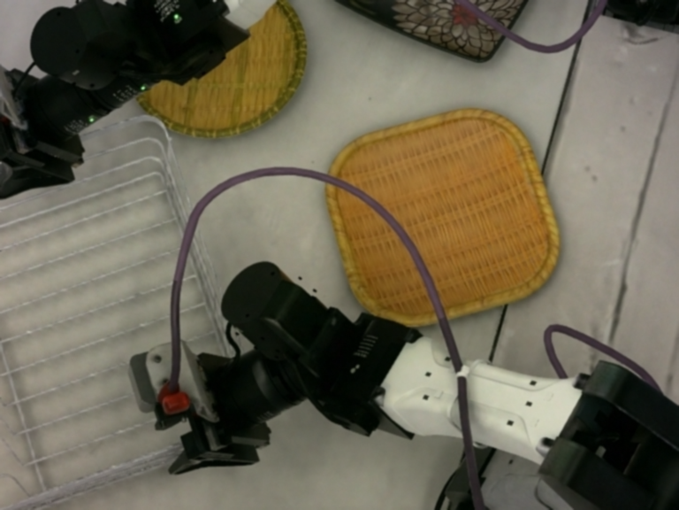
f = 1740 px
(1) I want to know how far point (272, 127) is from the white wire dish rack @ (126, 466). Answer in metres. Leave out the unit.
Solution: 0.40
(2) Let me know the depth of the white wire dish rack @ (126, 466). Answer in metres. Leave out the unit.
Solution: 1.48
(3) Along the viewing direction, how far away is point (269, 463)? Answer in metres. Leave out the unit.
Solution: 1.59
